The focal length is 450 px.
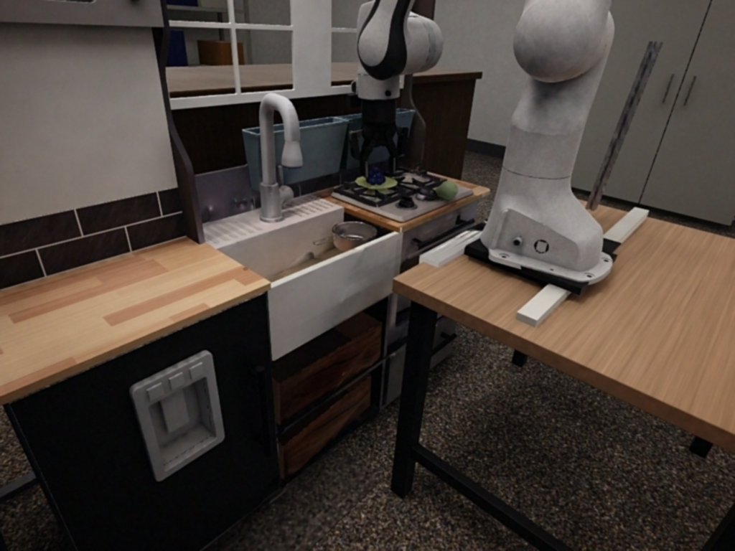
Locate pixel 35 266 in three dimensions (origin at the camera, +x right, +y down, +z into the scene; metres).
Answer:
(-0.494, -0.013, 0.668)

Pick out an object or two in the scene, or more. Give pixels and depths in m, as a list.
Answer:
- tap spout [290, 145]: 0.754 m

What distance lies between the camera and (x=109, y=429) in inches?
23.16

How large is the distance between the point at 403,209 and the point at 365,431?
560 mm

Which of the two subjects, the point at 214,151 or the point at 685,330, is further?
the point at 214,151

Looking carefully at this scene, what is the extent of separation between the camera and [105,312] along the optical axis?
2.007 feet

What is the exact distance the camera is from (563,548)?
731mm

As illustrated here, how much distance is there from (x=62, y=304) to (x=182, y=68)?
909mm

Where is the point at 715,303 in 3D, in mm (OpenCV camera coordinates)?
(553, 44, 712)

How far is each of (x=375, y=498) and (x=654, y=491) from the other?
2.067 feet

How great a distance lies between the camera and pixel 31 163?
0.62 metres

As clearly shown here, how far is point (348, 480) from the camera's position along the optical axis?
1001 millimetres

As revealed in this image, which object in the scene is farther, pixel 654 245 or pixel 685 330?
pixel 654 245

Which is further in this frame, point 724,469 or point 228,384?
point 724,469

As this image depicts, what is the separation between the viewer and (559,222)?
703 mm

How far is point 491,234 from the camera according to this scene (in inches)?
30.45

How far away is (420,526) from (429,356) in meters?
0.39

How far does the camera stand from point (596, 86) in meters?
0.68
